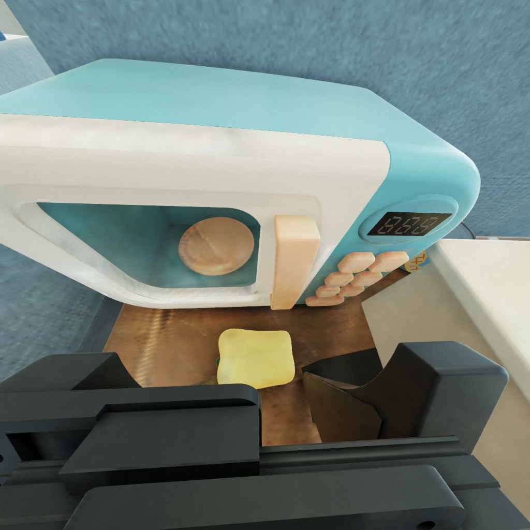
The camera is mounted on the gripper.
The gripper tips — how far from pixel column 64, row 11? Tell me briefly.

Estimated at 26.1 centimeters.

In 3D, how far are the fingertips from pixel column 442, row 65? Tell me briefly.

Estimated at 26.3 centimeters.

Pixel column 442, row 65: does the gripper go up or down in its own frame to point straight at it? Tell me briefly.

Move up.

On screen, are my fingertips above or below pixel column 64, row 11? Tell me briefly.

In the image, the fingertips are below pixel column 64, row 11.

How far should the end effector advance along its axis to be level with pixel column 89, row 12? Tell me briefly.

Something like 2.0 centimeters.

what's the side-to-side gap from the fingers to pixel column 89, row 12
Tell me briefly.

9.2 centimeters to the left or so.

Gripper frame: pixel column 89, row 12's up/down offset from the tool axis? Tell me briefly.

Go 23.9 centimeters up.

